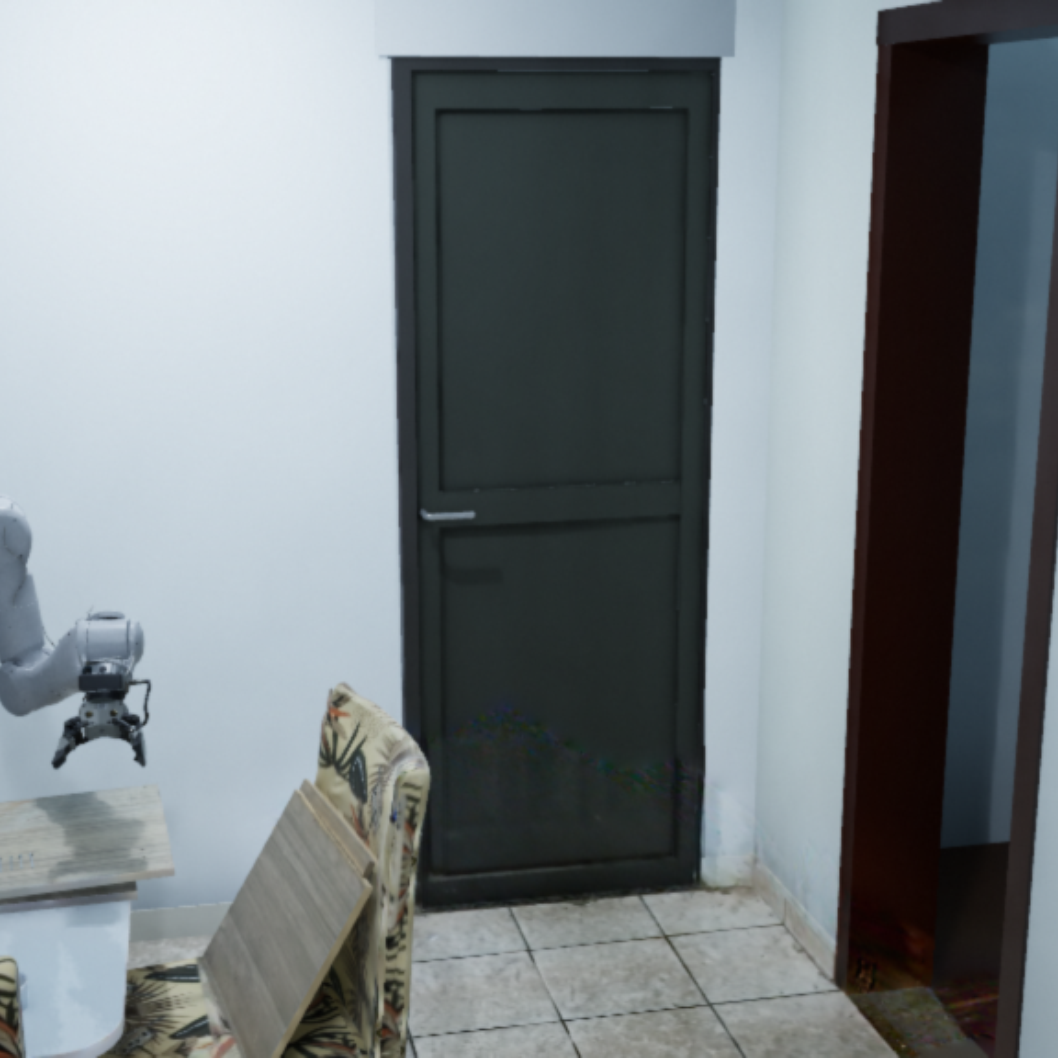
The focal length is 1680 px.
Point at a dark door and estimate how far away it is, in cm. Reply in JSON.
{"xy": [408, 327], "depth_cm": 394.5}
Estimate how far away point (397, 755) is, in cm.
268.8
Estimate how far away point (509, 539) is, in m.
4.14
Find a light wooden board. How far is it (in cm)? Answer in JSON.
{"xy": [87, 858], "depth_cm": 270.2}
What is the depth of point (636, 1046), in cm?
364.8
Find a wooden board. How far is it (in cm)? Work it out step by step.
Pixel: (269, 954)
Edge pixels: (233, 1021), (333, 837)
Size in pixels = sqrt((333 - 233)^2 + (1021 - 837)^2) = 209 px
True size: about 34.6 cm
Depth = focal length * true size / size in pixels = 1680 * 34.6 / 209 = 278.1 cm
